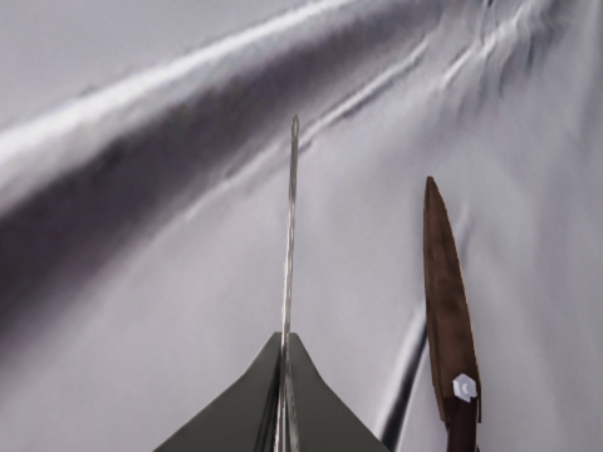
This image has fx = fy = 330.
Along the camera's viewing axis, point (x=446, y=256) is 19.7 cm out.
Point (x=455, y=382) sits 16.8 cm from the camera.
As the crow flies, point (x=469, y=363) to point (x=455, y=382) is 1.5 cm.
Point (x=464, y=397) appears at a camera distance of 16.5 cm.
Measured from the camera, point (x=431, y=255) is 19.7 cm away.
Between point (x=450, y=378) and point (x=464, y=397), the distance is 1.0 cm.
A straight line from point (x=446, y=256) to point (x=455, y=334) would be 4.4 cm long.
